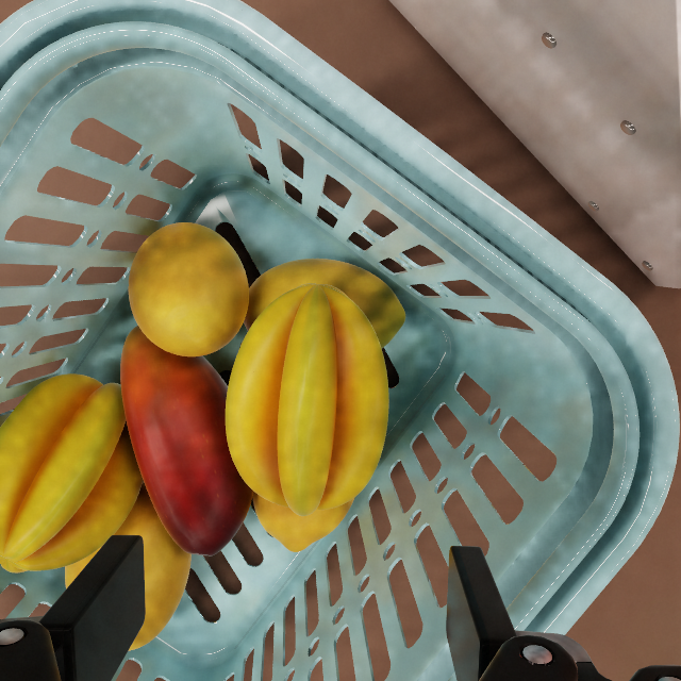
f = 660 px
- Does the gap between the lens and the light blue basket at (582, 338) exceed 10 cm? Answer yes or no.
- yes
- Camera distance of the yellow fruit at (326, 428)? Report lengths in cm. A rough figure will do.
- Depth: 27 cm.
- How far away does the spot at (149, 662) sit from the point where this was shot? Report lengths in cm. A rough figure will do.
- Maybe 38 cm.
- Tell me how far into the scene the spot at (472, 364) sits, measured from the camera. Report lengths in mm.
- 334 mm or so.
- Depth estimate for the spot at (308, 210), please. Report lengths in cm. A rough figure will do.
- I'd say 33 cm.
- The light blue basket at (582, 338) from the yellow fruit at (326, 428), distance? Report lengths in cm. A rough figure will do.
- About 12 cm apart.
